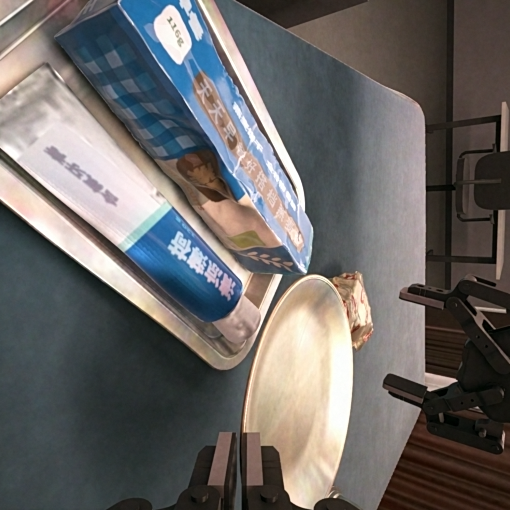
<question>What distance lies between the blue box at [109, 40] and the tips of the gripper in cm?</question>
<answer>18.2 cm</answer>
